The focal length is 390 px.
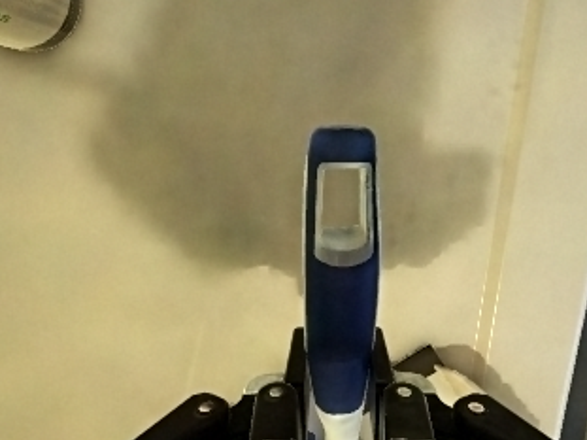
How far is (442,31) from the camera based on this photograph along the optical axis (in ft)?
0.523

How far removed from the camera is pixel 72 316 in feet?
0.673

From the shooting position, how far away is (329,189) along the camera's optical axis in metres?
0.179

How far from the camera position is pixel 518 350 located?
0.184 meters

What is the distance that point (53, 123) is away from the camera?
18.5 centimetres

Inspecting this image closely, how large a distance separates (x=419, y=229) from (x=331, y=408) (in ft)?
0.286

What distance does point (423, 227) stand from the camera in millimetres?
178

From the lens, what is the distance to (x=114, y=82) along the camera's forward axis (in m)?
0.179

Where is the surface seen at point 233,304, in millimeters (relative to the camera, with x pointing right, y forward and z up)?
(-26, 196, -41)

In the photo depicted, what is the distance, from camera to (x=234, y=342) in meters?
0.200

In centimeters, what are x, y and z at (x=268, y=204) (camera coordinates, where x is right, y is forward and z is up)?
(-0.9, 18.3, 0.7)

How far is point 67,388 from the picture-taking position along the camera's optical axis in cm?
21.4

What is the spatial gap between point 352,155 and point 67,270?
15.8 cm

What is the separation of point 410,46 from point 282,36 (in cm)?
5.6

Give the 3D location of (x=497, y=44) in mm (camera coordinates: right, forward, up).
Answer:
(90, 158, 76)
